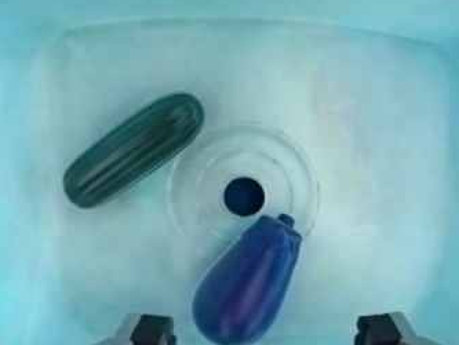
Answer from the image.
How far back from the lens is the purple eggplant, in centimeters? 11.9
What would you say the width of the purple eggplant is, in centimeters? 3.1
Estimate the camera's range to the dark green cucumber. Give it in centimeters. 11.6
